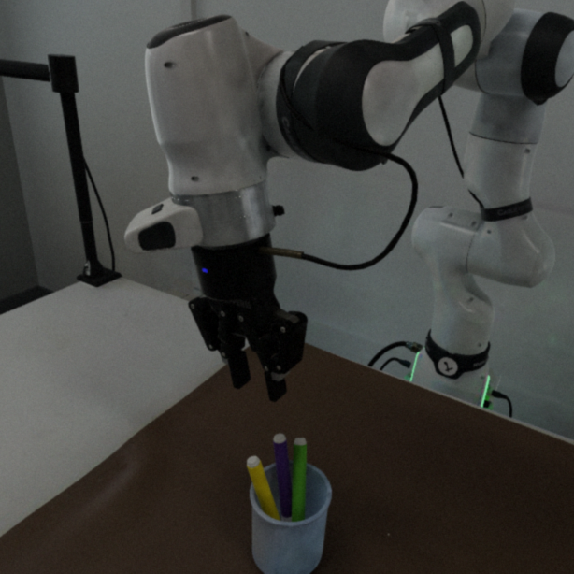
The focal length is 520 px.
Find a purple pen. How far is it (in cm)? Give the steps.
Location: (287, 498)
Edges: (279, 433), (288, 517)
Span in pixels = sqrt((288 - 279)**2 + (517 - 433)**2) = 84 px
True span ~ 10.3 cm
Distance = focal length * true span / span in pixels = 520 * 10.3 / 84 = 63.8 cm
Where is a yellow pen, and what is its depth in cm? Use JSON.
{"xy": [270, 509], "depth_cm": 58.5}
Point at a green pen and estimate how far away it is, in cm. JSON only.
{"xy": [297, 471], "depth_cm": 60.7}
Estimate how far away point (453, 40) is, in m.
0.491
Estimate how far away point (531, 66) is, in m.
0.662
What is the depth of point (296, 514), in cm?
60.5
